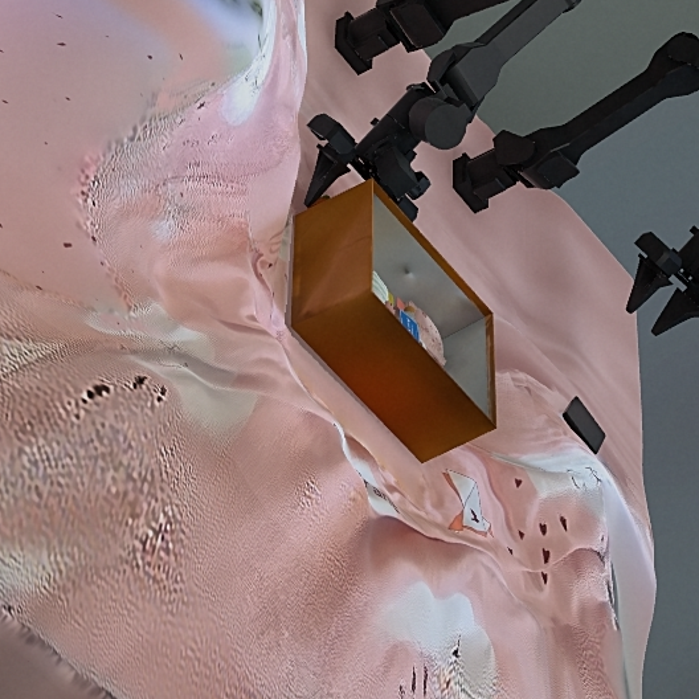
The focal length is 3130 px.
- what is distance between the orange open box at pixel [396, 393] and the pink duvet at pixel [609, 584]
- The real-world distance between the orange open box at pixel [396, 393] and the pink duvet at pixel [609, 584] is approximately 0.5 meters.
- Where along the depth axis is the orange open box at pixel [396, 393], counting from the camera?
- Along the camera's viewing axis, the orange open box at pixel [396, 393] is 3.9 meters out.
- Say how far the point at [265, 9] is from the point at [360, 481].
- The straight-line distance between the point at [265, 9] and the point at [360, 481] is 0.6 meters.
